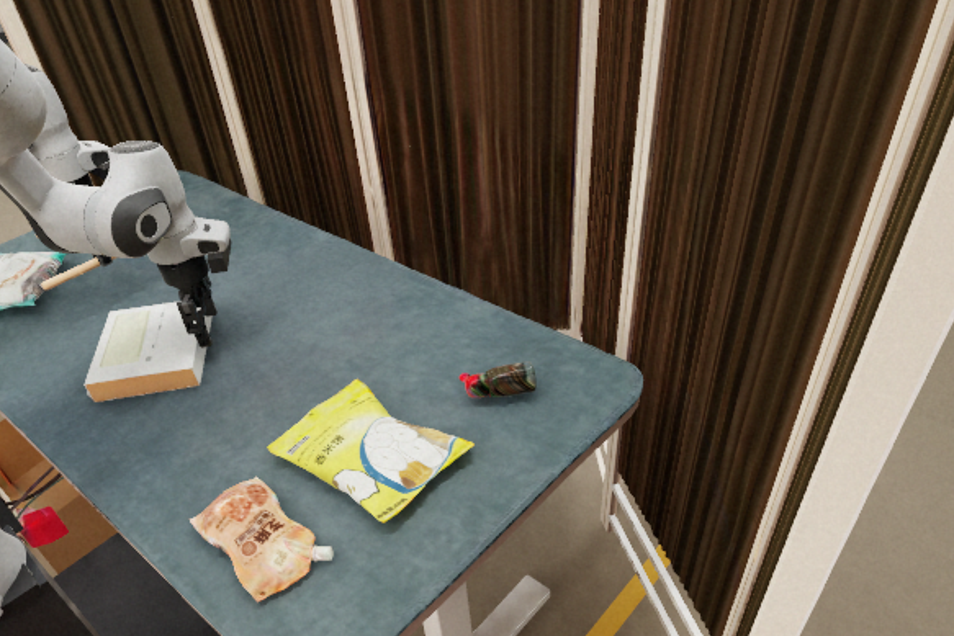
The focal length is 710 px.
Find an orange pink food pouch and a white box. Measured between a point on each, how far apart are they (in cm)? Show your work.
Orange pink food pouch: at (272, 555), depth ≈ 90.6 cm
White box: at (175, 355), depth ≈ 119.4 cm
Gap in the image plane ≈ 36.3 cm
Depth gap = 119.4 − 90.6 = 28.8 cm
Total distance = √(gap in the image plane² + depth gap²) = √(36.3² + 28.8²) = 46.3 cm
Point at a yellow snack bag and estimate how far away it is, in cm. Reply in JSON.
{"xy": [388, 483], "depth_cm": 95.8}
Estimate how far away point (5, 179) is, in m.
0.93
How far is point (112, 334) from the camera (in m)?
1.25
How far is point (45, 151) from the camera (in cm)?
115.3
